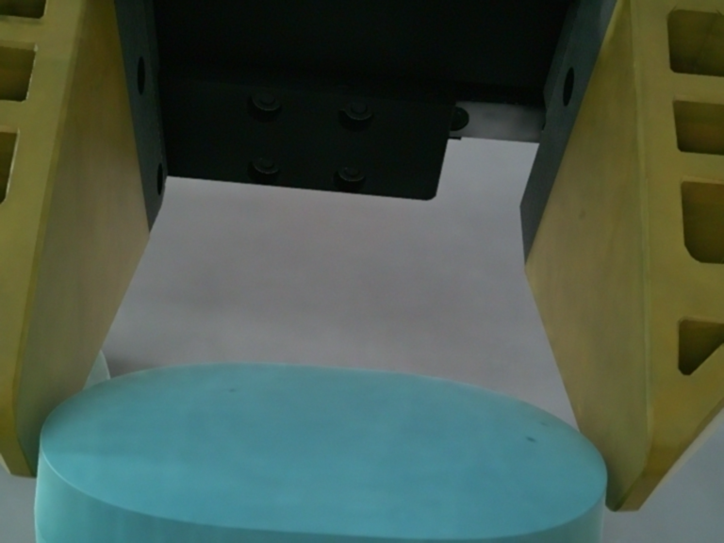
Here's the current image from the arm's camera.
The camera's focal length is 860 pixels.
1. How far must I push the gripper forward so the fingertips line up with the point at (x=11, y=179) in cm? Tell me briefly.
The point at (x=11, y=179): 1.4cm.
2. How far must I push the gripper forward so the fingertips line up with the point at (x=357, y=57) in cm? Tell me briefly.
The point at (x=357, y=57): 7.6cm.
3. How far must I push the gripper forward so the fingertips line up with the point at (x=272, y=216) in cm? Tell me briefly.
The point at (x=272, y=216): 24.5cm.
4. Is the point at (x=11, y=179) left or right of the robot hand? Tell me briefly.
My answer: left.
5. Tell me whether the point at (x=272, y=216) is left or right of the end effector. Tell me briefly.
Left, as far as I can tell.
6. How far do I need to slide sideways to line up with the point at (x=357, y=57) in cm? Tell me briefly.
0.4cm to the right, approximately.
